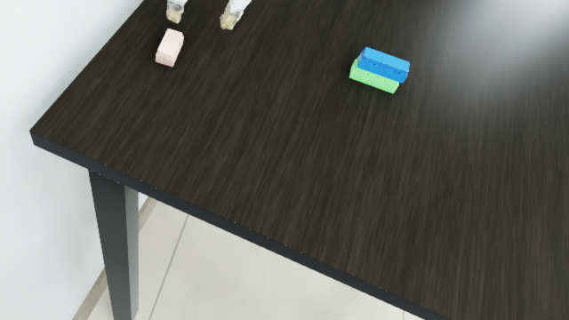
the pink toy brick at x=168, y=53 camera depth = 50 centimetres
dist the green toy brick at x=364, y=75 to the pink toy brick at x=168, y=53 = 22 centimetres
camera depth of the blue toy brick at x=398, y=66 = 55 centimetres
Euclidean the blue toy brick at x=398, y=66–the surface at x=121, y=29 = 31 centimetres
